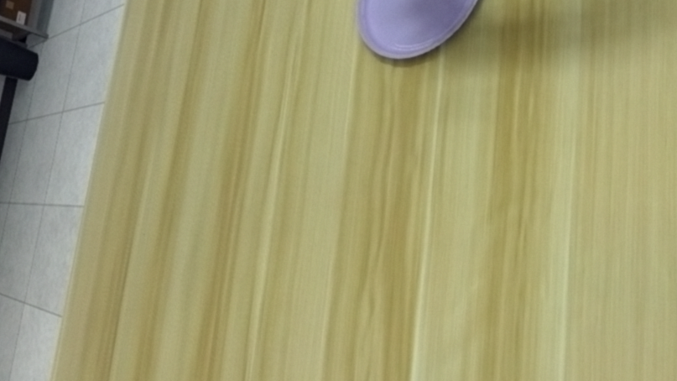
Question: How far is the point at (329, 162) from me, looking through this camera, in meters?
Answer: 0.738 m, roughly.

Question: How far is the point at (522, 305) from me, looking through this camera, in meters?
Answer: 0.531 m, roughly.

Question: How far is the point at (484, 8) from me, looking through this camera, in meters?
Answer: 0.620 m, roughly.

